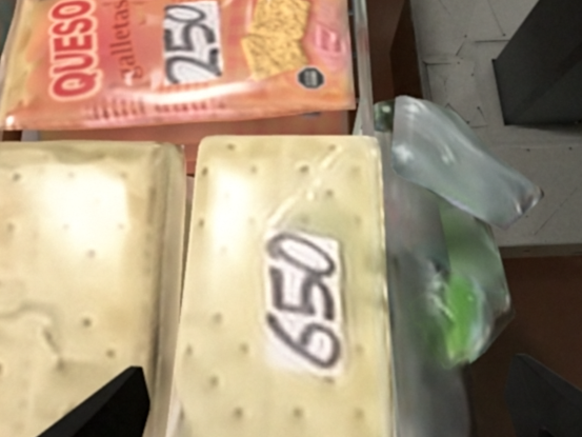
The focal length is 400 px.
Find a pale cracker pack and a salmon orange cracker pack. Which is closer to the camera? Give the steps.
Pale cracker pack: at (326, 406), depth ≈ 9.7 cm
Salmon orange cracker pack: at (300, 19), depth ≈ 13.2 cm
Comparison: 9.7 < 13.2
Closer to the camera: pale cracker pack
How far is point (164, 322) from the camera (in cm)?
11.3
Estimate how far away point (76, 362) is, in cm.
10.3
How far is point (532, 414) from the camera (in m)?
0.09
